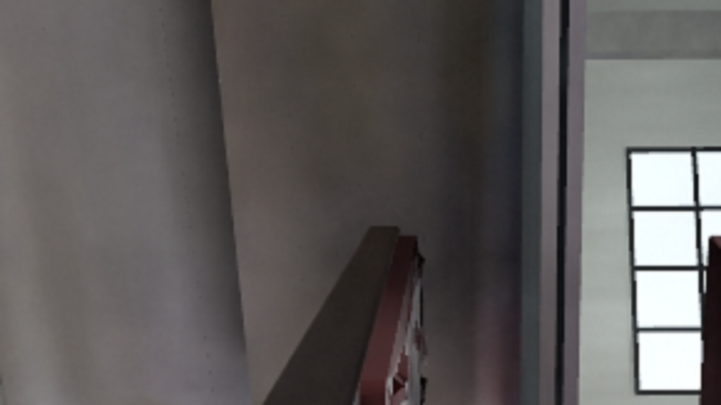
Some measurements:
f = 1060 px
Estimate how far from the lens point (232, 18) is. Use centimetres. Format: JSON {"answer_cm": 12.2}
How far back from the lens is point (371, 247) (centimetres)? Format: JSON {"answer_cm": 11.0}
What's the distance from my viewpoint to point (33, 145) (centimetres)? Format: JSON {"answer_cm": 13.9}
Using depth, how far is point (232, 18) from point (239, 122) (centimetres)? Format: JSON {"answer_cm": 1.2}
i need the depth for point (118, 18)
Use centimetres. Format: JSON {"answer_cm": 13.3}
